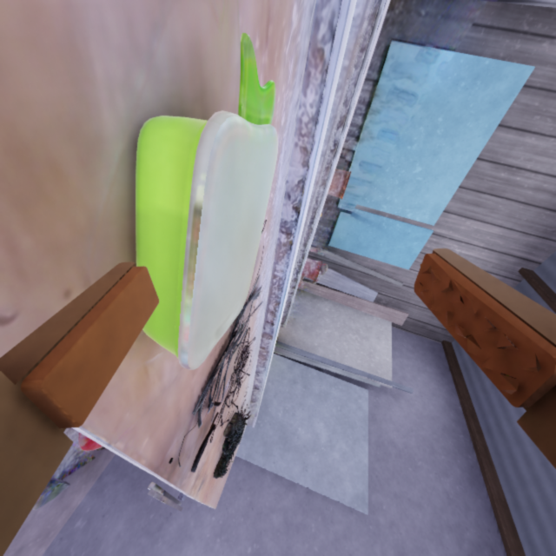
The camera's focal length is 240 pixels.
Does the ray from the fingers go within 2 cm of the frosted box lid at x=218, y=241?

no

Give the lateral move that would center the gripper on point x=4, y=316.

left by 11.2 cm

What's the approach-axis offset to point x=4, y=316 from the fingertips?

2.1 cm

